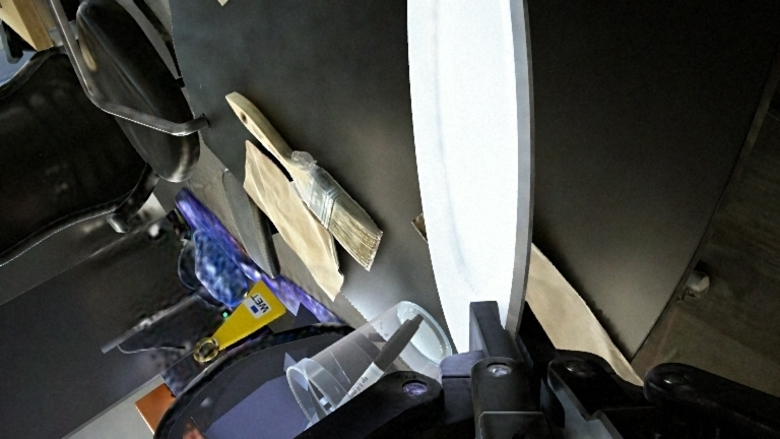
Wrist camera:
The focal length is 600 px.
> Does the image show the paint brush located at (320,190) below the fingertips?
No.
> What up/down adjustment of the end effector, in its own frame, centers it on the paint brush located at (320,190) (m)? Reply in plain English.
The TCP, moving up or down in gripper coordinates to center on the paint brush located at (320,190), needs to go 0.033 m down.
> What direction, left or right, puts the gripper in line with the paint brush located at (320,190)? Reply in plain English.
The lateral correction needed for the paint brush located at (320,190) is to the left.
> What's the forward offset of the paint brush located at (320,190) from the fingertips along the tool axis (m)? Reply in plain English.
The fingertips would draw level with the paint brush located at (320,190) after a forward move of 0.333 m.
